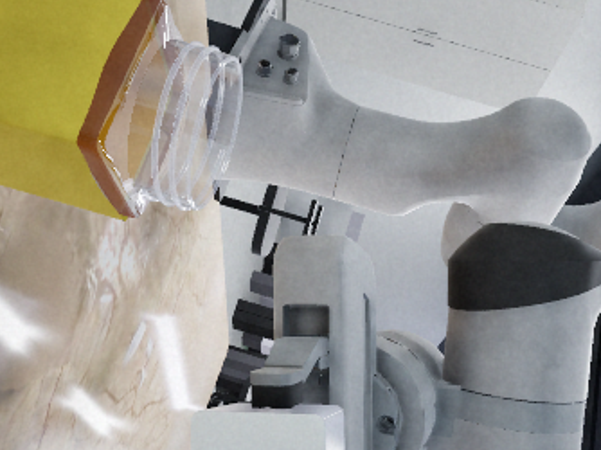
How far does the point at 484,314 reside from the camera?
38.9cm

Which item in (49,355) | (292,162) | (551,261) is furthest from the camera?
(292,162)

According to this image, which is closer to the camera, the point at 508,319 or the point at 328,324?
the point at 328,324

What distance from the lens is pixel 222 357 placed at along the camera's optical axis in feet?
3.935

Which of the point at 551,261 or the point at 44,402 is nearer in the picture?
the point at 551,261

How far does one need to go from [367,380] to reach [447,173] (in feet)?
1.213

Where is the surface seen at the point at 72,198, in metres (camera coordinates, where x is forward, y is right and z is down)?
(0.209, -0.073, -0.008)

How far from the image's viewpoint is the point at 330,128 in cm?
68.1

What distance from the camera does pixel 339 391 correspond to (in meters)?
0.285

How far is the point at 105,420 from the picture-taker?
1.961 feet

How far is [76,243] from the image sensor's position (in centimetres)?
43.5

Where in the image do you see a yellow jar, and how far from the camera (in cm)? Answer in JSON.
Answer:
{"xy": [51, 36], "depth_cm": 17.8}

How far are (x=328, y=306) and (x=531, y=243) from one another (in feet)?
0.522

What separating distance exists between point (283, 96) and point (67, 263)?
1.055ft

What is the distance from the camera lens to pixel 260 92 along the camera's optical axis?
2.202 feet

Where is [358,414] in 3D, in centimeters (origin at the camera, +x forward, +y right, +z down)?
(30.9, 3.0, 9.6)

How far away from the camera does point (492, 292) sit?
0.385 meters

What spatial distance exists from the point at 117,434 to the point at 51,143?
1.809 ft
